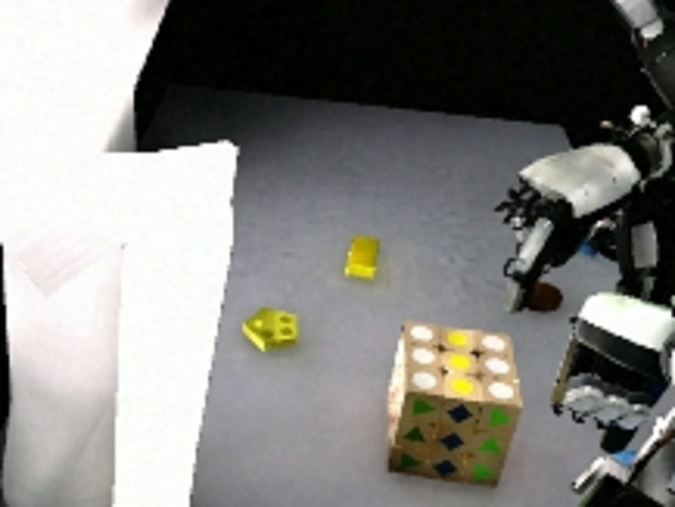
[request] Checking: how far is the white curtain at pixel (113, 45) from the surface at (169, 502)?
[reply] ~45.6 cm.
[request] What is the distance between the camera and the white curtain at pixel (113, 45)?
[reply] ~84.9 cm.
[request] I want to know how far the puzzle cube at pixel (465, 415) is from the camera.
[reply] ~68.1 cm.
